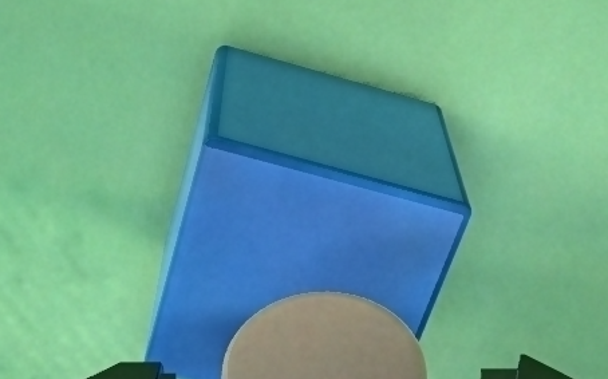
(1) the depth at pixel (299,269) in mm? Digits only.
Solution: 128
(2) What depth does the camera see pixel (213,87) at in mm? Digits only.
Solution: 134
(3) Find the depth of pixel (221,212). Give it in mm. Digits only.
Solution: 124
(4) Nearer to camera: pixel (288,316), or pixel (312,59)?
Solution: pixel (288,316)
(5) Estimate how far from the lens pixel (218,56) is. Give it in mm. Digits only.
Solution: 142
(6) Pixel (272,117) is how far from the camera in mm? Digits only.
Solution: 130
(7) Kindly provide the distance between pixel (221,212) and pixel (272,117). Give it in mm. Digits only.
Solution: 13
